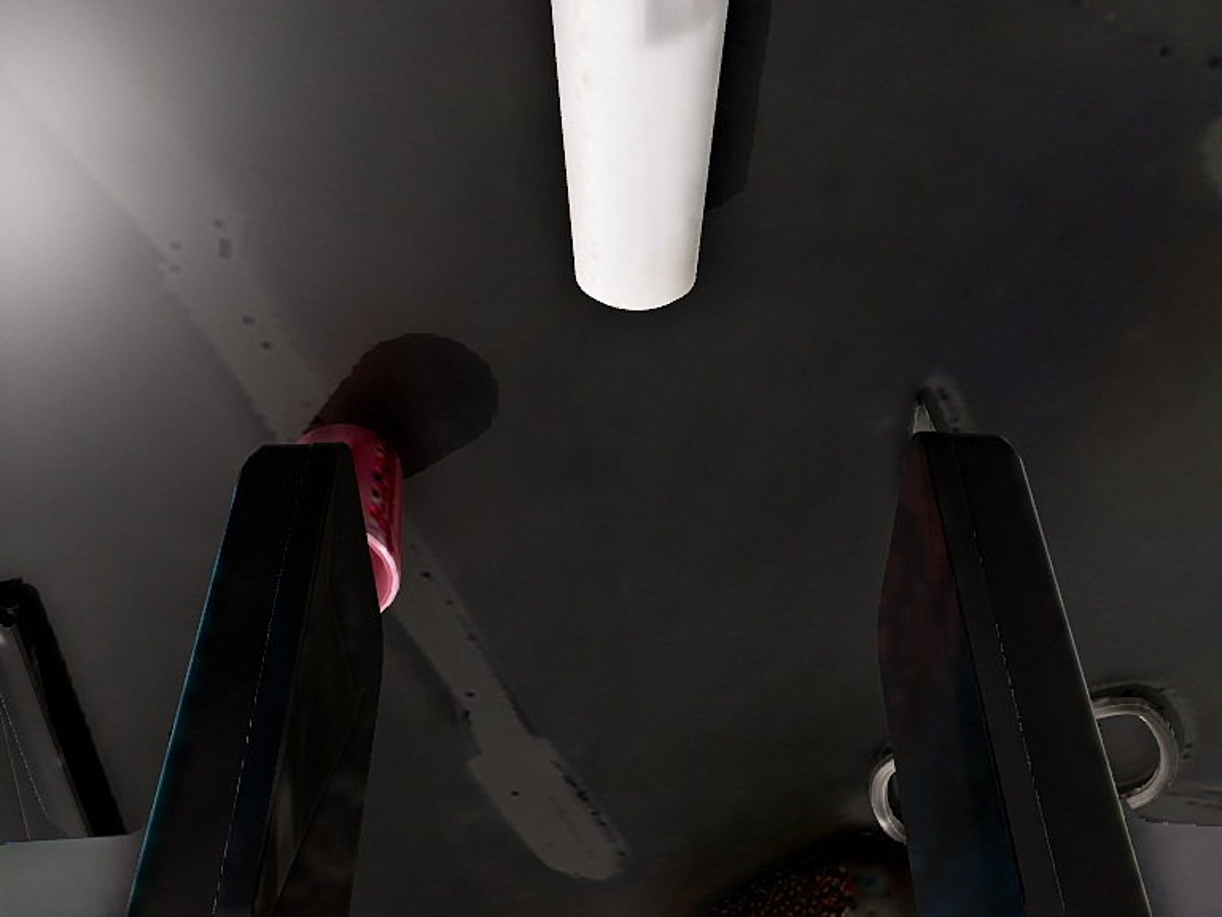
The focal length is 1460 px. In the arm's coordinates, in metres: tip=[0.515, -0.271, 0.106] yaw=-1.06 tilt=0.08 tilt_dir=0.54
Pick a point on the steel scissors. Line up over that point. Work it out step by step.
Steel scissors: at (1108, 707)
Spot straight below the gripper: (625, 187)
Gap right in the picture ≈ 0.067 m
Gap up in the picture ≈ -0.088 m
Picture right, in the arm's axes = (cos(yaw), sin(yaw)) = (cos(-1.06), sin(-1.06)) = (0.489, -0.872)
Picture up, in the arm's axes = (-sin(yaw), cos(yaw)) = (0.872, 0.489)
Move = gap right · picture right + gap up · picture up = 0.067 · (0.489, -0.872) + (-0.088) · (0.872, 0.489) = (-0.044, -0.101) m
Target = tip + move = (0.515, -0.271) + (-0.044, -0.101) = (0.471, -0.372) m
Distance to move = √((-0.044)² + (-0.101)²) = 0.110 m
Lined up to begin with (within 0.02 m)? 0.110 ≥ 0.02, so no
